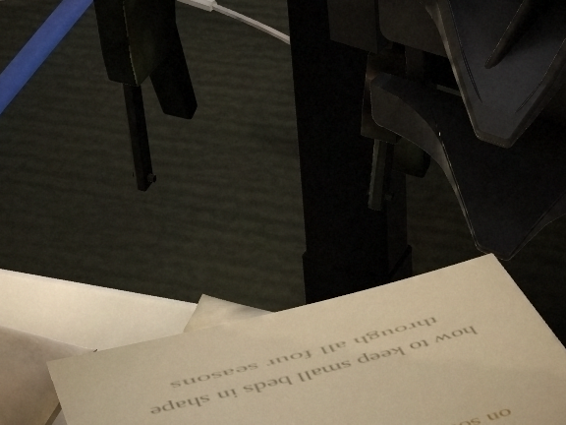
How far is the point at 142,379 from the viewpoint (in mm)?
380

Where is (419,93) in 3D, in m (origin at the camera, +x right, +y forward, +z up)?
(0.054, 0.538, 0.047)

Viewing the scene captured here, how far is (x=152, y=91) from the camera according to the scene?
6.659 feet

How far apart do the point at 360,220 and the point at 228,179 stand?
0.800m

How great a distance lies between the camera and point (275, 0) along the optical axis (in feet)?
7.277

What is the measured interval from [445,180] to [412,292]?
1.416m

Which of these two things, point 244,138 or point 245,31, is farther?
point 245,31

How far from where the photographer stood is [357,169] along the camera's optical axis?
1029 mm

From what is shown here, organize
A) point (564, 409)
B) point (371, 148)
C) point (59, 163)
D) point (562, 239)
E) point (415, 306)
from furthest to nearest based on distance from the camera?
point (59, 163) → point (562, 239) → point (371, 148) → point (415, 306) → point (564, 409)

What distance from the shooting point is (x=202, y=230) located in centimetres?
176.5

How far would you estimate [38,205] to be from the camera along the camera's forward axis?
183.1cm

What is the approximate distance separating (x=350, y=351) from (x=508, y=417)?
5.0 centimetres

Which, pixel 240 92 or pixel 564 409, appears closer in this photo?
pixel 564 409

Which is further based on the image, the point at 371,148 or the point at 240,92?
the point at 240,92

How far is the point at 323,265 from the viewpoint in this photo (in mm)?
1107

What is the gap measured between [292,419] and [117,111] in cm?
165.8

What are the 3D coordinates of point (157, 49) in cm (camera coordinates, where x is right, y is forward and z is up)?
(-8.1, 87.6, 10.5)

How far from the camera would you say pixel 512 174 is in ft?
1.607

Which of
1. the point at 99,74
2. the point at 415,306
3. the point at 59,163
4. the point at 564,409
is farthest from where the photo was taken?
the point at 99,74

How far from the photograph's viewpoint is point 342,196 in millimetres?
1054

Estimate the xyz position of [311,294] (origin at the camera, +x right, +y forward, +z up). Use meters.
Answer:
(0.023, 1.136, -0.069)

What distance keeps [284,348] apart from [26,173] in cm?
154.4

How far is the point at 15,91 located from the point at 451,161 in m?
1.634
